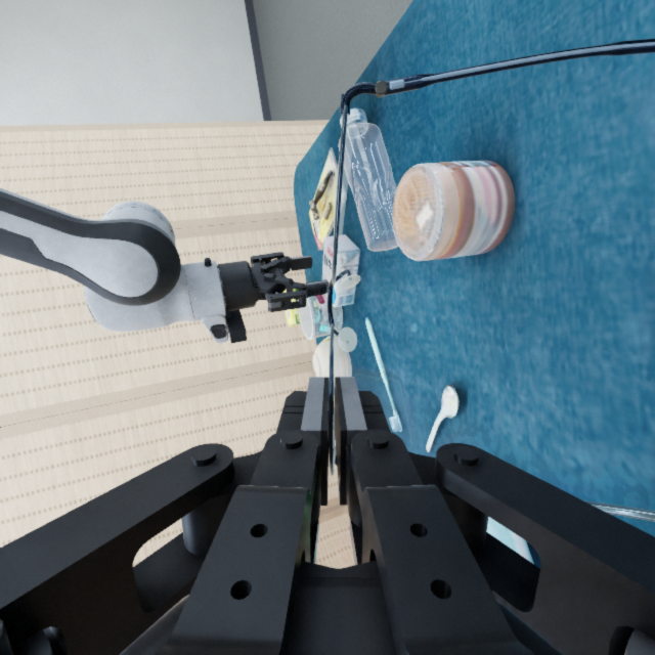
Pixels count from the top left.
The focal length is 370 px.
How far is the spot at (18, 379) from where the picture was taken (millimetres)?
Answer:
Around 1031 mm.
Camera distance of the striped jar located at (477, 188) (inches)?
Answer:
Around 11.3 in.
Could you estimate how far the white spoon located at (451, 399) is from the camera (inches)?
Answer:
Around 16.8 in.
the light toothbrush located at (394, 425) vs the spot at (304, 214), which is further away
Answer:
The spot at (304, 214).
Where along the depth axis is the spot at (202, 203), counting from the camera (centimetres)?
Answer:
Around 122.5 cm.
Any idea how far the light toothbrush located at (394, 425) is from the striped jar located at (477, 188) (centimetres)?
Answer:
Around 37.4 cm.
